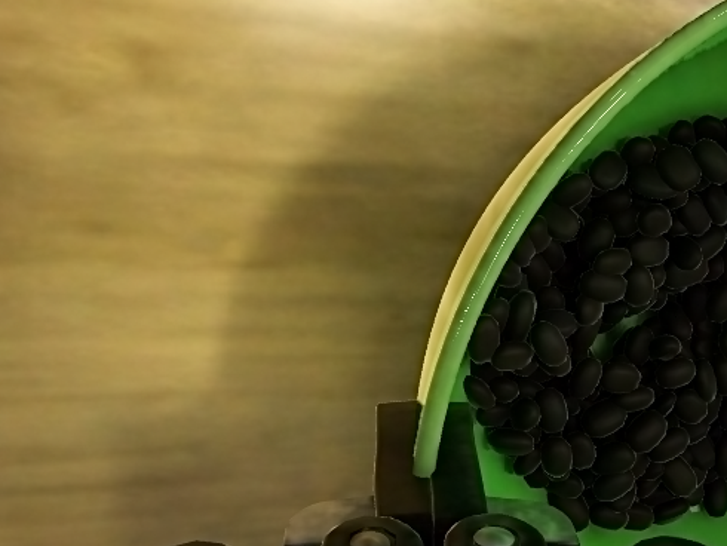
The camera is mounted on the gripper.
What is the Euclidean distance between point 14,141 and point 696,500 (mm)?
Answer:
168
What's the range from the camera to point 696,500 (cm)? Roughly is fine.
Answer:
21
